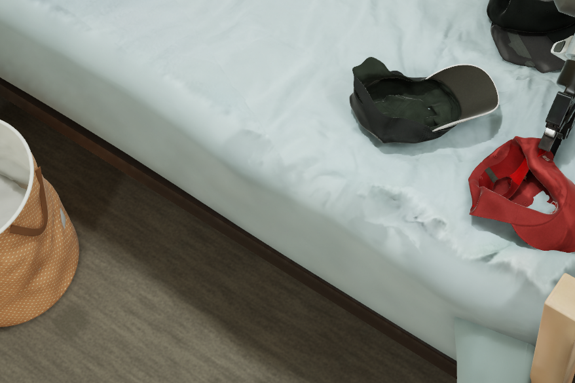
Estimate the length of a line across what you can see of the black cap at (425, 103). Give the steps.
True size ≈ 28.0 cm
Endpoints: (349, 98), (496, 108)
Size in the image = √((496 - 349)² + (108 - 98)²) = 147 px
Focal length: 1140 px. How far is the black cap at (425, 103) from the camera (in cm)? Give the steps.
Depth = focal length × true size / size in the image = 1140 × 28.0 / 147 = 217.1 cm
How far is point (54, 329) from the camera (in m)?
3.011
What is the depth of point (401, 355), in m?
2.854
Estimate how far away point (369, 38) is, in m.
2.318
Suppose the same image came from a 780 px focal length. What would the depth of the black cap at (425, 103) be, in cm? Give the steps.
Depth = focal length × true size / size in the image = 780 × 28.0 / 147 = 148.6 cm
